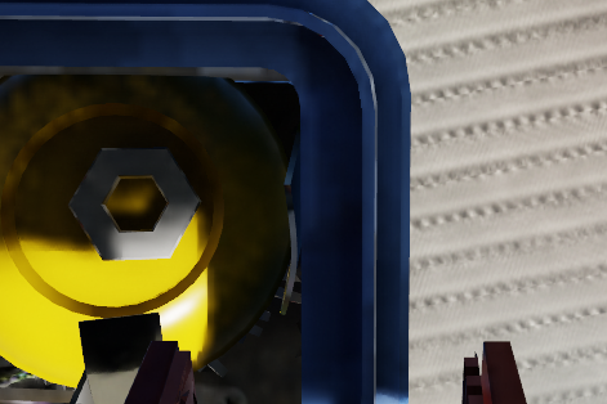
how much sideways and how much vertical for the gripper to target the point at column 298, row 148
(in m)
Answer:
0.006 meters left; 0.028 meters up
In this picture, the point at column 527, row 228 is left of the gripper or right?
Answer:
right
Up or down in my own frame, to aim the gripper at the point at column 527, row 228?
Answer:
down
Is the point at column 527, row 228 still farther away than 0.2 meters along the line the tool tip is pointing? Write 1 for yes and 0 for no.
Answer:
0
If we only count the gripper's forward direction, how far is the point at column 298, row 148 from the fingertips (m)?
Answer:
0.028 meters
